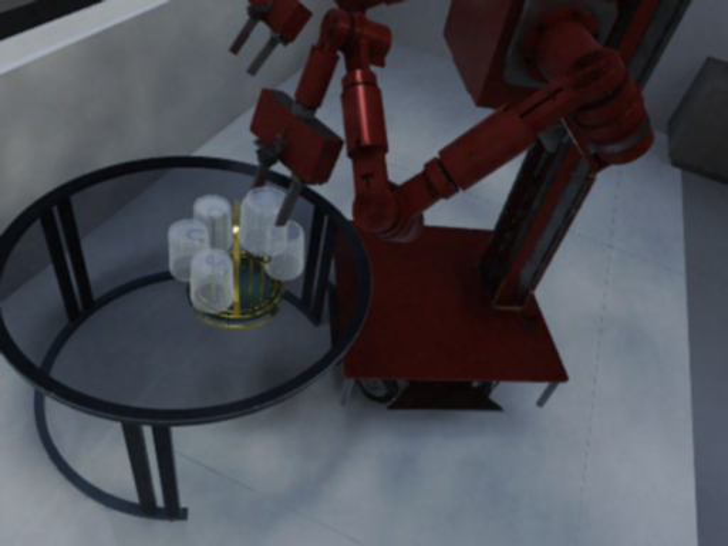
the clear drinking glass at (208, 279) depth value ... 1.0 m
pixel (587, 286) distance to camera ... 2.1 m
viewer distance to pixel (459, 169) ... 0.8 m
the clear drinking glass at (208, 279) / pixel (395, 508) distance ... 0.8 m
